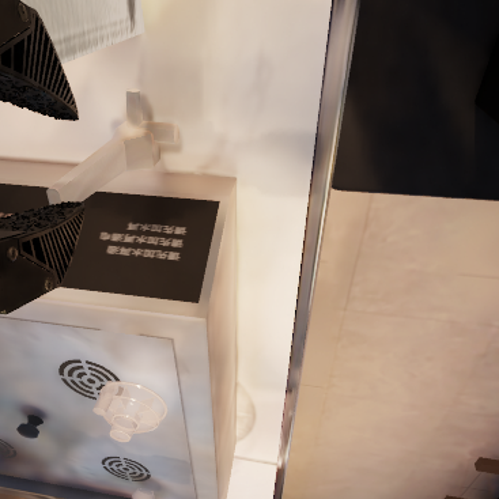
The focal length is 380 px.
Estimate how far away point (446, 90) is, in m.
0.780
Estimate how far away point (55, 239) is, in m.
0.153
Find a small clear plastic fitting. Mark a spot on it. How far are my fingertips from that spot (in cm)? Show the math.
Where the fingertips would meet: pixel (71, 162), depth ≈ 18.9 cm
Small clear plastic fitting: pixel (135, 414), depth ≈ 39.3 cm
Ahead = object depth - fingertip depth = 39.3 - 18.9 = 20.4 cm
Right of the fingertips ≈ -2.2 cm
Down from the fingertips ≈ 20.1 cm
Straight-line distance = √(ahead² + right² + down²) = √(20.4² + (-2.2)² + 20.1²) = 28.7 cm
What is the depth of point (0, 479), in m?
0.634
